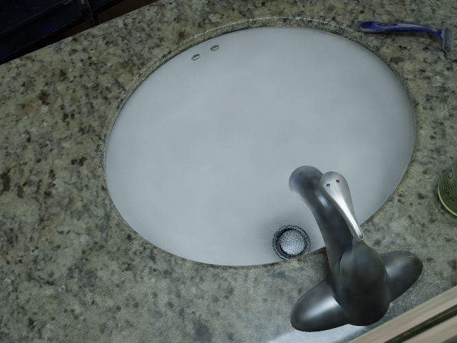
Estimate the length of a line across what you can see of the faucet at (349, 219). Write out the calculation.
Physical size ≈ 12.4 cm
Edge pixels: (338, 173), (368, 294)
Apparent size = √((368 − 338)² + (294 − 173)²) = 125 px
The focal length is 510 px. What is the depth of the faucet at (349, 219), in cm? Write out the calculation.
Distance from the camera = focal length × physical size / apparent size = 510 × 12.4 / 125 = 50.6 cm
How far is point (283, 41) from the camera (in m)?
0.785
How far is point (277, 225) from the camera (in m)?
0.777
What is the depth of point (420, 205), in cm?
61.0
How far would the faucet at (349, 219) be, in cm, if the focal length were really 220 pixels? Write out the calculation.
Distance from the camera = focal length × physical size / apparent size = 220 × 12.4 / 125 = 21.8 cm
